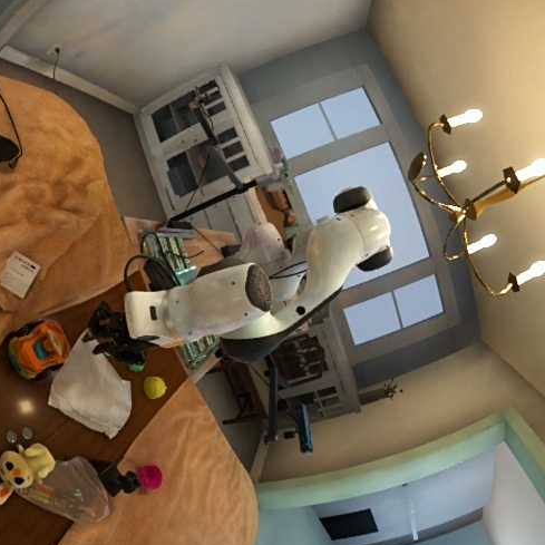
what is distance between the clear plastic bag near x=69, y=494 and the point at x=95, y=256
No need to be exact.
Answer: about 53 cm
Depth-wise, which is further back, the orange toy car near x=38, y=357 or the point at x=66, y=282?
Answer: the point at x=66, y=282
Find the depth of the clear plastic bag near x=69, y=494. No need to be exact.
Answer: about 32 cm
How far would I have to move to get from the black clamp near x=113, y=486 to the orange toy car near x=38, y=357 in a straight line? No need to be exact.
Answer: about 26 cm
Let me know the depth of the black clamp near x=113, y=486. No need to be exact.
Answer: about 38 cm
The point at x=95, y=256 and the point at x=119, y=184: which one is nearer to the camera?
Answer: the point at x=95, y=256
